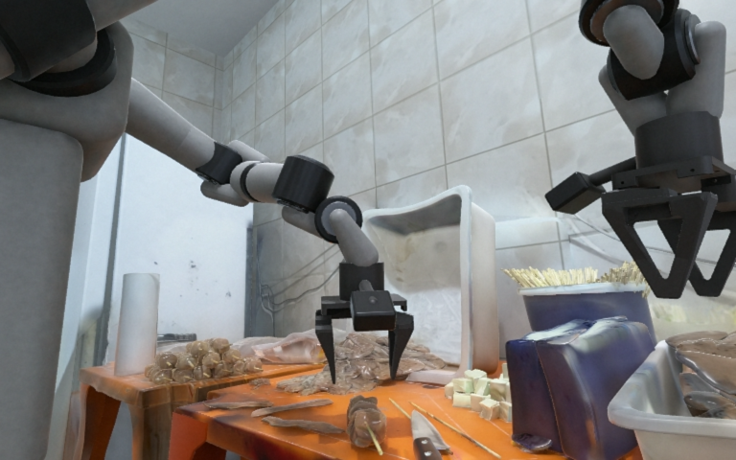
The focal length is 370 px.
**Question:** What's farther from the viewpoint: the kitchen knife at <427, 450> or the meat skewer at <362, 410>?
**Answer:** the meat skewer

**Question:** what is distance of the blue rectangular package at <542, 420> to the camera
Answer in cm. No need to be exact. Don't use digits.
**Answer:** forty centimetres

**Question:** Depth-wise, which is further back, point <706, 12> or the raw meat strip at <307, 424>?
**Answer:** point <706, 12>

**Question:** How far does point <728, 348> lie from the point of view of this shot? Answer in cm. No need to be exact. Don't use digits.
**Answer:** forty-six centimetres

